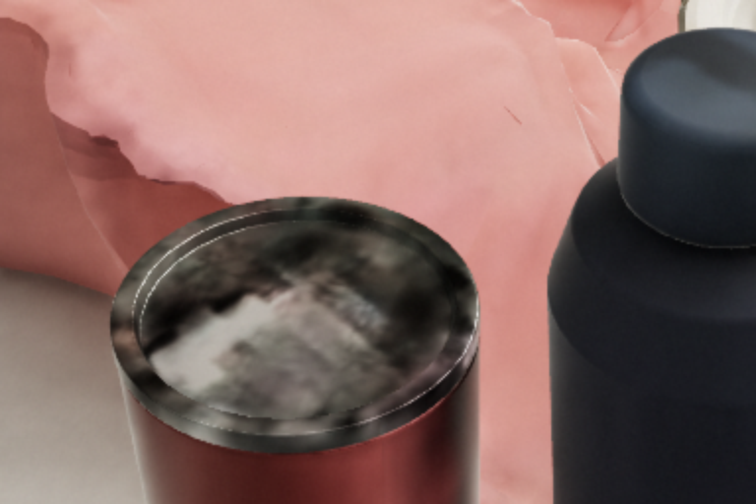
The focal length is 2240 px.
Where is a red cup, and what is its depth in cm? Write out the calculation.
Pixel: (302, 355)
Edge pixels: (144, 492), (480, 492)
Apparent span = 480 - 144 = 336 px
Physical span ≈ 7.9 cm
Depth = focal length * physical span / apparent span = 2240 * 7.9 / 336 = 52.7 cm
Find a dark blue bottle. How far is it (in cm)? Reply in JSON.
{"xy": [690, 288], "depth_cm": 44.6}
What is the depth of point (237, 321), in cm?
51.2
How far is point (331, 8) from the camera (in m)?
0.703
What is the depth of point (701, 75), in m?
0.441
